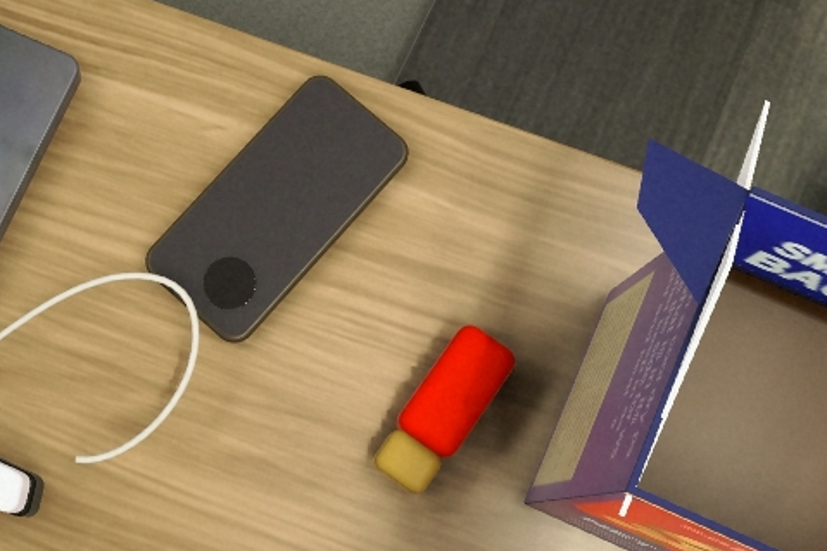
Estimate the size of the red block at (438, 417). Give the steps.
Real span ≈ 9.4 cm
Opposite edges: (393, 482), (493, 338)
Apparent span = √((493 - 393)² + (482 - 338)²) = 175 px
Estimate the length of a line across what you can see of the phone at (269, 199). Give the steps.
Real span ≈ 7.5 cm
Opposite edges: (229, 163), (326, 251)
Apparent span = √((326 - 229)² + (251 - 163)²) = 131 px
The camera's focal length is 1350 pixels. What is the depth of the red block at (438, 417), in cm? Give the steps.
Distance = focal length · real span / apparent span = 1350 · 9.4 / 175 = 72.5 cm
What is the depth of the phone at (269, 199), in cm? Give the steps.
Distance = focal length · real span / apparent span = 1350 · 7.5 / 131 = 77.3 cm
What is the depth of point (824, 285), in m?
0.597
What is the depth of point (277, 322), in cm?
76.7
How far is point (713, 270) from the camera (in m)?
0.540
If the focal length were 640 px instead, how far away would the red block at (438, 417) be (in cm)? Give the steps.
Distance = focal length · real span / apparent span = 640 · 9.4 / 175 = 34.4 cm
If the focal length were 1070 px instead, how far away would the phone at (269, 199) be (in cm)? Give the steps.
Distance = focal length · real span / apparent span = 1070 · 7.5 / 131 = 61.3 cm
